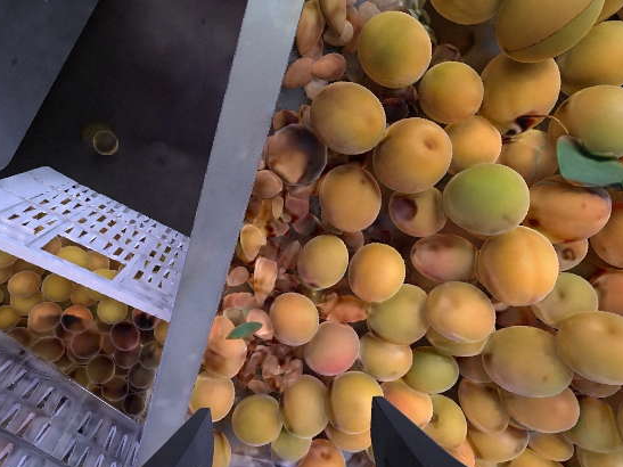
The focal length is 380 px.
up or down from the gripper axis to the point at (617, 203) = up
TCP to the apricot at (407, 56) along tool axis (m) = 0.13
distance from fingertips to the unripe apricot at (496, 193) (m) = 0.17
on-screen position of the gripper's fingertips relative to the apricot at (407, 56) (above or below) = below
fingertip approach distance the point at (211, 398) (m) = 0.14
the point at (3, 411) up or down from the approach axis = down
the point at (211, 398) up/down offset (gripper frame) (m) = down by 0.12
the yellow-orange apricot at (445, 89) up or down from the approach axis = up
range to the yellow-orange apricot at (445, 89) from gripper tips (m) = 0.19
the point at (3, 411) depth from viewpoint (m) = 0.38
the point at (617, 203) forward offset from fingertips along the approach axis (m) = 0.15
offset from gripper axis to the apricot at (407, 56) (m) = right by 0.06; up by 0.11
